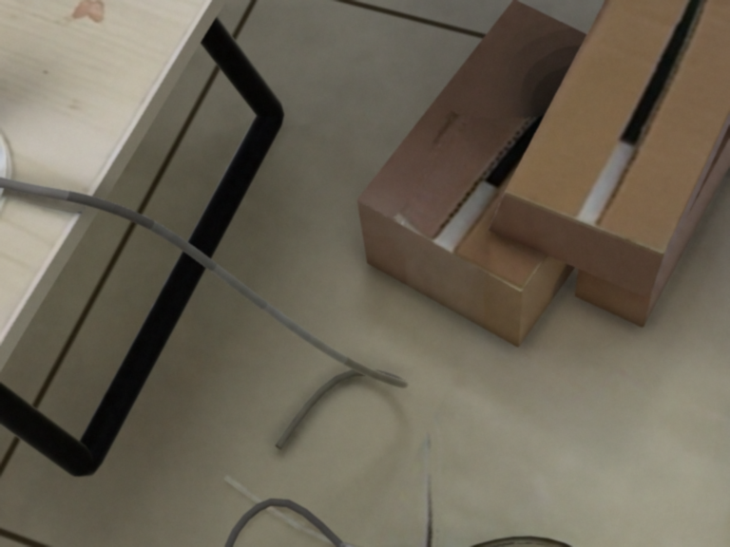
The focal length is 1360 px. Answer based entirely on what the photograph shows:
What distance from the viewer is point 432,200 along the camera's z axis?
0.75 meters

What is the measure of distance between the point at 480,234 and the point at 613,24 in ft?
0.43

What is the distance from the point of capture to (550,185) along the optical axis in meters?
0.68

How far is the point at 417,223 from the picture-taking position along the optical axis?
743 mm

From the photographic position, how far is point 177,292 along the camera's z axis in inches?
31.72

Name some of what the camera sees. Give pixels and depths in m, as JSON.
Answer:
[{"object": "grey glue gun cord", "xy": [66, 194], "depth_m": 0.573}]

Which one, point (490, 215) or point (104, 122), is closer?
point (104, 122)

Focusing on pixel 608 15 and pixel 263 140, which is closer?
pixel 608 15

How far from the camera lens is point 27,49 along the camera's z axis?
61.8 centimetres

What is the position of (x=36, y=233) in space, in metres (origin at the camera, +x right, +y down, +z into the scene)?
(-0.139, -0.017, 0.576)

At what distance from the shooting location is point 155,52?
0.61 metres

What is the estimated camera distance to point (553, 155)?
68.2 centimetres

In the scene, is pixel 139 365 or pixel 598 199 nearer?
pixel 598 199

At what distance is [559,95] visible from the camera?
696 millimetres

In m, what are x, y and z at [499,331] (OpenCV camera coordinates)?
(0.077, 0.034, 0.786)

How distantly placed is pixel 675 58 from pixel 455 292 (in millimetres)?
178

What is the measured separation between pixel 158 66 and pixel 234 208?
0.23 meters

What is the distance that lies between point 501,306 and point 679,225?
11.6cm
